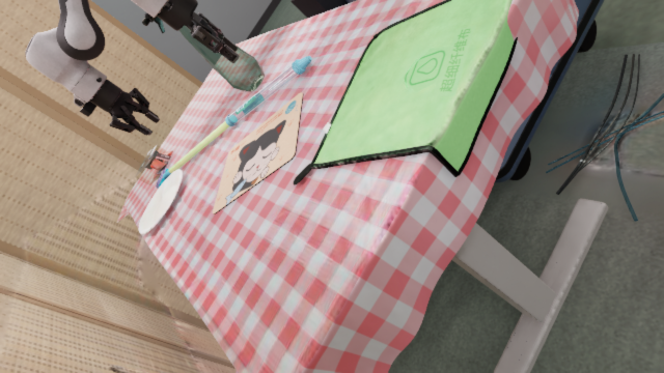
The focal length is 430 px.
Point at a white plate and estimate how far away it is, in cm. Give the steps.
Position in the image: (158, 210)
Opposite edges: (142, 234), (180, 170)
Apparent span = √((180 − 142)² + (234 − 170)²) = 74 px
Physical span ≈ 19.9 cm
Depth = focal length × physical span ÷ apparent span = 430 × 19.9 ÷ 74 = 115.6 cm
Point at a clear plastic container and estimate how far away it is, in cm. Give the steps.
Position in the image: (158, 170)
Opposite edges: (145, 183), (166, 151)
Apparent span = √((166 − 145)² + (183 − 151)²) = 38 px
Physical span ≈ 12.6 cm
Depth = focal length × physical span ÷ apparent span = 430 × 12.6 ÷ 38 = 142.6 cm
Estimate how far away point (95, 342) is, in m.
1.123
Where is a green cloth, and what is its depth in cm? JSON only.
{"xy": [426, 85], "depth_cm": 58.8}
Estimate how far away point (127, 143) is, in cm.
178.0
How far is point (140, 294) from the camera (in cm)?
180.4
